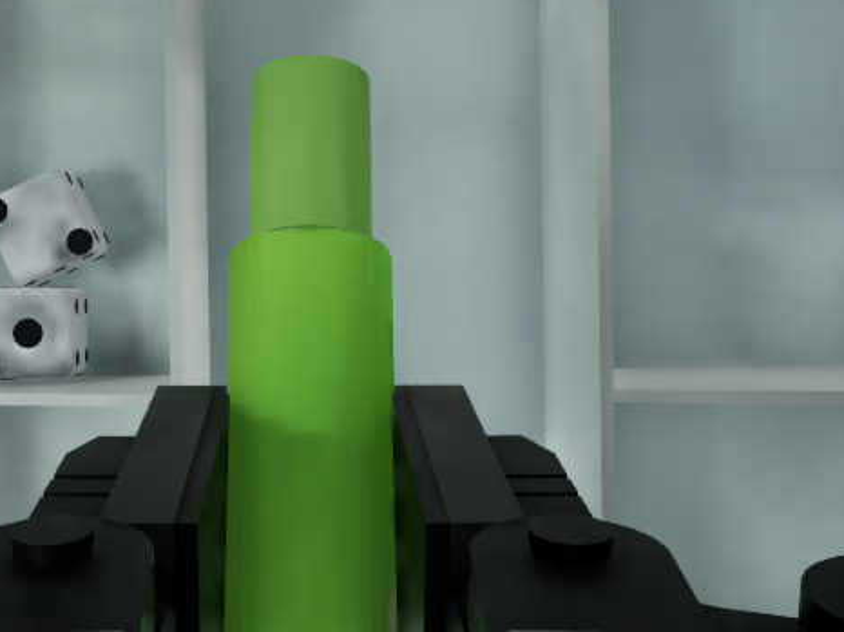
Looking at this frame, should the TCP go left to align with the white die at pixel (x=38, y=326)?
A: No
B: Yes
B: Yes
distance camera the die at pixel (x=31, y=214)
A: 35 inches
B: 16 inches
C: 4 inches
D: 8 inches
D: 8 inches
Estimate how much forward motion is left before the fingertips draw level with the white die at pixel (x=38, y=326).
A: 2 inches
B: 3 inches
B: 3 inches
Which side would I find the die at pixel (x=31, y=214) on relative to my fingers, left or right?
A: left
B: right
A: left
